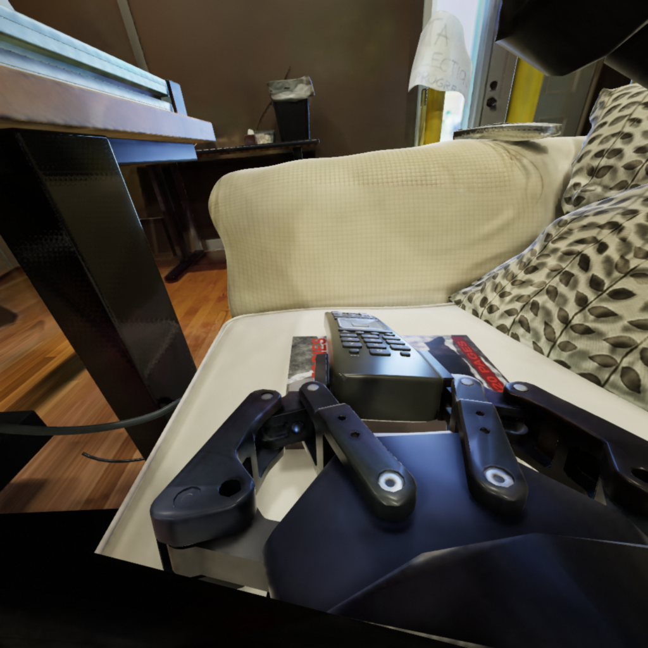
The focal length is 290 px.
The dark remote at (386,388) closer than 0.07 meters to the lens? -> No.
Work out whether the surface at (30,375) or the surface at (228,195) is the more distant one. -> The surface at (30,375).
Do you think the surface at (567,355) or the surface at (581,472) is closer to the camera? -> The surface at (581,472).
